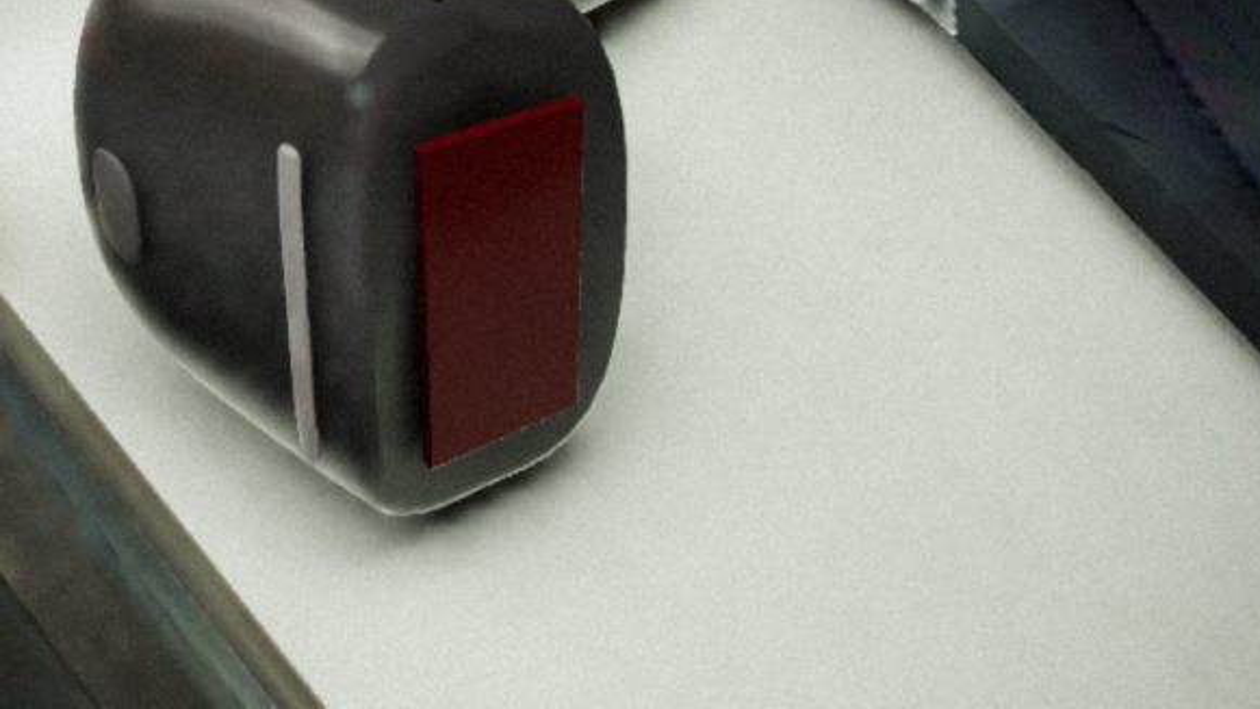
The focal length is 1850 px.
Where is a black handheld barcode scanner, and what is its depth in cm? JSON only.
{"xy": [358, 233], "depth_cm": 19.3}
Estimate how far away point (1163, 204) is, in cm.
27.5
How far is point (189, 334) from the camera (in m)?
0.220
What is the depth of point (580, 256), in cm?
21.5
